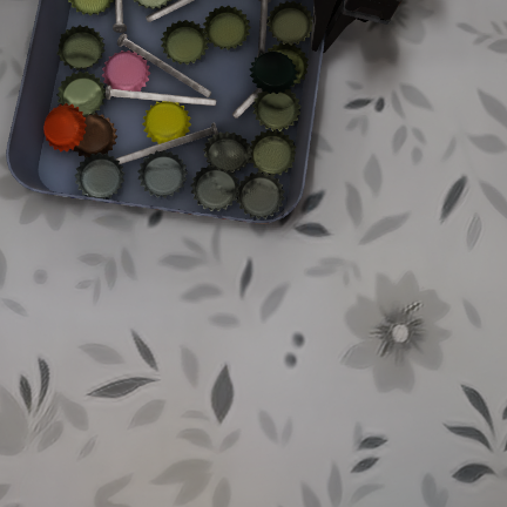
Camera distance of the dark green bottle cap at [272, 68], in centimeters? Return JSON.
Answer: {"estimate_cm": 56.2}
the orange bottle cap at [62, 127], width
I need it in centimeters. Return JSON.
Answer: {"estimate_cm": 2.9}
How far should the jaws open to grab the yellow bottle cap at [159, 124], in centimeters? Return JSON.
Answer: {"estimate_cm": 2.9}
